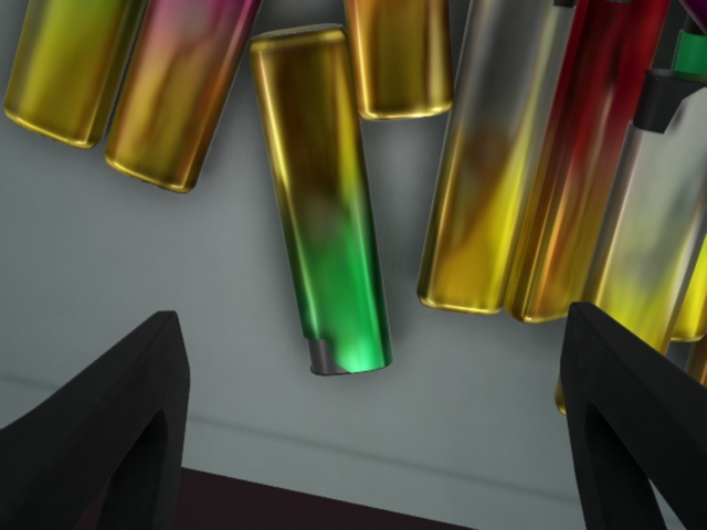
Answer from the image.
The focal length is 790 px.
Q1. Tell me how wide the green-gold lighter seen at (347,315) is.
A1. 2.1 cm

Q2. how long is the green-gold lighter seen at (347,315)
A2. 8.1 cm

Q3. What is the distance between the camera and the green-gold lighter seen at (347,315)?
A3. 18.4 cm

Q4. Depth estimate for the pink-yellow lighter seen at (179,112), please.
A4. 16.4 cm

